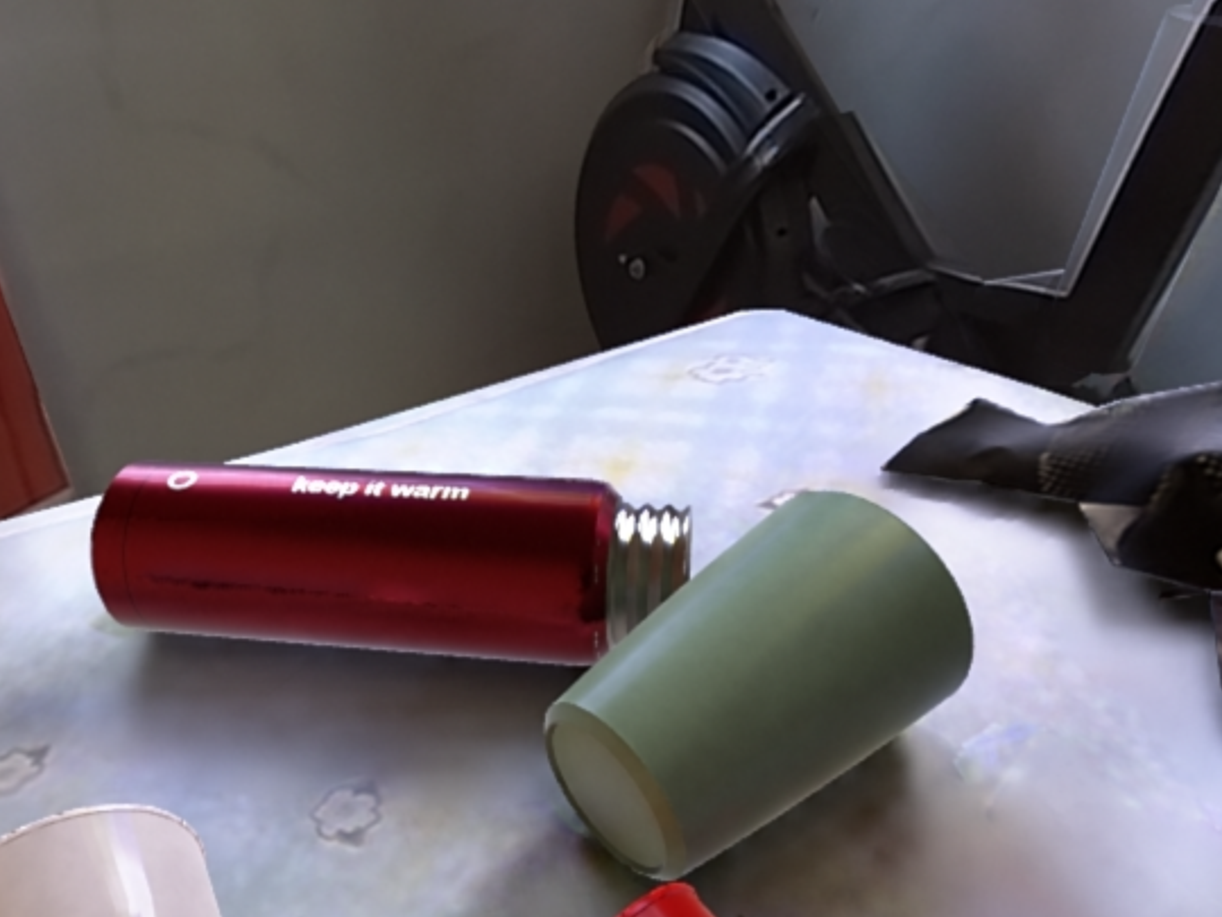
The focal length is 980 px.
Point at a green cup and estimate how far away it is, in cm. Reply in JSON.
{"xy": [799, 616], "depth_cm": 24.5}
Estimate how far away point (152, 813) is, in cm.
21.8
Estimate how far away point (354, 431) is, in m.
0.50
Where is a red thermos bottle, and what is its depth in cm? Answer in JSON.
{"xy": [535, 564], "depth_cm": 29.7}
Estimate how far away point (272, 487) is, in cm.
32.5
